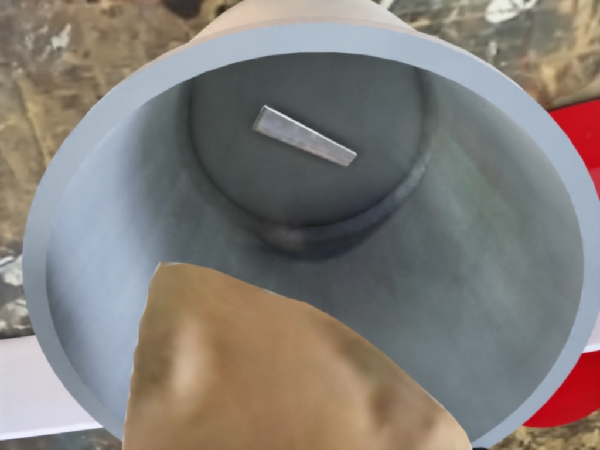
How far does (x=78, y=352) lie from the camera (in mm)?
135

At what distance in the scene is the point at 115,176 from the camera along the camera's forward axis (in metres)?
0.152

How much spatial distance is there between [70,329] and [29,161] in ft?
0.385

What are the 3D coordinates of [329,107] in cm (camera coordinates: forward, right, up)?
(21.4, 1.0, 4.1)

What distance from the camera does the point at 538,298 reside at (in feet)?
0.462

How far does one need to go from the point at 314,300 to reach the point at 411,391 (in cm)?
11.8

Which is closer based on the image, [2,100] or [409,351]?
[409,351]

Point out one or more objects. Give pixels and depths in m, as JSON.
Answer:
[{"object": "small white offcut", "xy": [266, 123], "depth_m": 0.211}]

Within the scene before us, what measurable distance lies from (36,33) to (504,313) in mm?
172

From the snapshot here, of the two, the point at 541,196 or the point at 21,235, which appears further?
the point at 21,235

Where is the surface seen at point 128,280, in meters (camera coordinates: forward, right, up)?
(0.163, -0.046, -0.015)

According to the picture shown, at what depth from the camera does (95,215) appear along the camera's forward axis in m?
0.143

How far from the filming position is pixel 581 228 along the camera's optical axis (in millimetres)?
115

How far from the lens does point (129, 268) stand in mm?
164

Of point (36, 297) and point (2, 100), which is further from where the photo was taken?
point (2, 100)

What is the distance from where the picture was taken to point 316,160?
0.224m

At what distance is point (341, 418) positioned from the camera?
8.7 centimetres

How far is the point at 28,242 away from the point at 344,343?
6.5 cm
